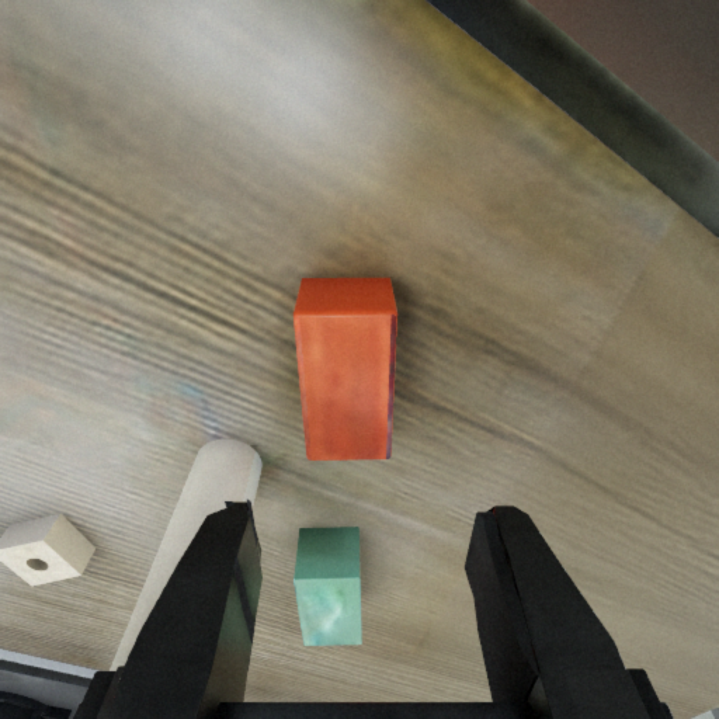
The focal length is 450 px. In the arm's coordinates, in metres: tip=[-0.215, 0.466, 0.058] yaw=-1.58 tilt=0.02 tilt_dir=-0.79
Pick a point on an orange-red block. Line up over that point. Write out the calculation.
Orange-red block: at (344, 399)
Where the gripper would land: (361, 408)
Error right in the image ~ -0.005 m
Error up in the image ~ 0.004 m
Image right, in the arm's axes = (cos(yaw), sin(yaw)) = (cos(-1.58), sin(-1.58)) = (-0.009, -1.000)
Image up, in the arm's axes = (-sin(yaw), cos(yaw)) = (1.000, -0.009)
Move = error right * image right + error up * image up = -0.005 * (-0.009, -1.000) + 0.004 * (1.000, -0.009) = (0.004, 0.005) m
New position = tip + move = (-0.215, 0.466) + (0.004, 0.005) = (-0.211, 0.471) m
Distance to move = sqrt(0.004**2 + 0.005**2) = 0.006 m
Lined up before moving (within 0.02 m)? 0.006 < 0.02, so yes
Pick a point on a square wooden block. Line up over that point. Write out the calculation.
Square wooden block: at (56, 551)
Where the gripper would land: (361, 408)
Error right in the image ~ -0.141 m
Error up in the image ~ -0.094 m
Image right, in the arm's axes = (cos(yaw), sin(yaw)) = (cos(-1.58), sin(-1.58)) = (-0.009, -1.000)
Image up, in the arm's axes = (-sin(yaw), cos(yaw)) = (1.000, -0.009)
Move = error right * image right + error up * image up = -0.141 * (-0.009, -1.000) + (-0.094) * (1.000, -0.009) = (-0.093, 0.142) m
New position = tip + move = (-0.215, 0.466) + (-0.093, 0.142) = (-0.308, 0.608) m
Distance to move = sqrt((-0.093)**2 + 0.142**2) = 0.170 m
Lined up before moving (within 0.02 m)? 0.170 >= 0.02, so no
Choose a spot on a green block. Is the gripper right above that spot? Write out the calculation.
Green block: at (333, 596)
Where the gripper would land: (361, 408)
Error right in the image ~ -0.012 m
Error up in the image ~ -0.111 m
Image right, in the arm's axes = (cos(yaw), sin(yaw)) = (cos(-1.58), sin(-1.58)) = (-0.009, -1.000)
Image up, in the arm's axes = (-sin(yaw), cos(yaw)) = (1.000, -0.009)
Move = error right * image right + error up * image up = -0.012 * (-0.009, -1.000) + (-0.111) * (1.000, -0.009) = (-0.111, 0.013) m
New position = tip + move = (-0.215, 0.466) + (-0.111, 0.013) = (-0.326, 0.479) m
Distance to move = sqrt((-0.111)**2 + 0.013**2) = 0.112 m
Lined up (within 0.02 m)? 0.112 >= 0.02, so no
